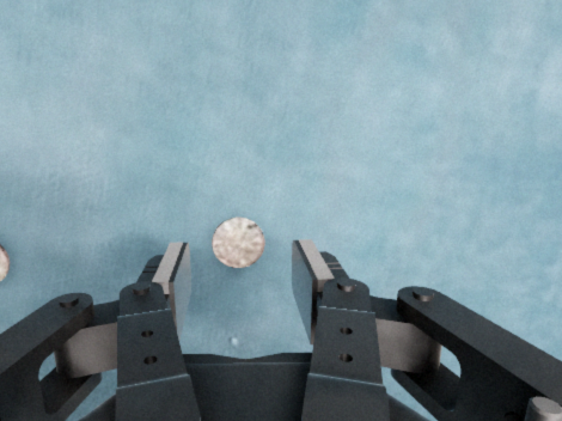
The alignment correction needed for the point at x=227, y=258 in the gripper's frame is 5 mm left and 12 mm down.
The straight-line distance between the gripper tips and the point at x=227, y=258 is 41 mm.
